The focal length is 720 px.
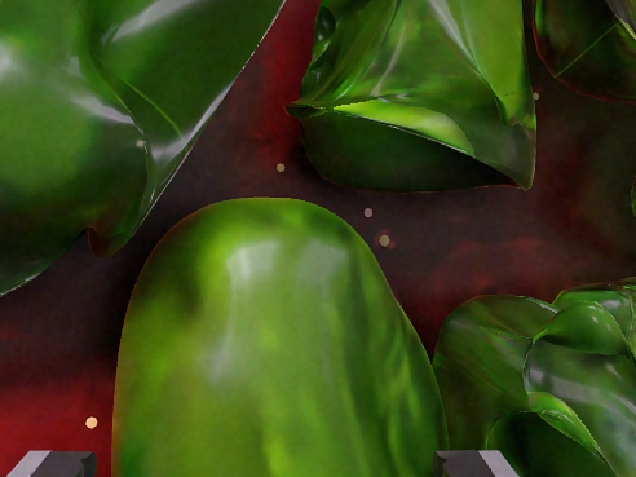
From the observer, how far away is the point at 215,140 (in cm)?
20.6

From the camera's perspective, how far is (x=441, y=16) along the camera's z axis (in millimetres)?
172

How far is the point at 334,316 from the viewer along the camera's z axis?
156 mm

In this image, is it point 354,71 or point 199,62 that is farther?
point 354,71

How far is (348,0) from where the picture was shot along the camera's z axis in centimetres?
20.1

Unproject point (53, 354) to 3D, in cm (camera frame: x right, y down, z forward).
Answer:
(-7.0, 3.1, 18.6)

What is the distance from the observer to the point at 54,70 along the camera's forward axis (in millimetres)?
130

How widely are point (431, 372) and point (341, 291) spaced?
0.041 meters

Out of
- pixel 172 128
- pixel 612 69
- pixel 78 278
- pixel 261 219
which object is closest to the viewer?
pixel 172 128

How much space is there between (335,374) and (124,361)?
0.159 ft

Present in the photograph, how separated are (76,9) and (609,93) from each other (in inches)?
6.70

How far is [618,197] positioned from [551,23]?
0.073 m

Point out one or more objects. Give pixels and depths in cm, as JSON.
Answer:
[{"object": "small green pepper", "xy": [415, 126], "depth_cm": 17.6}]

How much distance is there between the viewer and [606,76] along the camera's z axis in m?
0.229

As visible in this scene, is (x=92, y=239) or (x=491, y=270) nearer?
(x=92, y=239)

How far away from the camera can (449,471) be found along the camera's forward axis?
15.3cm

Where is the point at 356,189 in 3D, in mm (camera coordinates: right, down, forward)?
(12, -15, 222)

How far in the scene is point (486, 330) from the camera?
209 mm
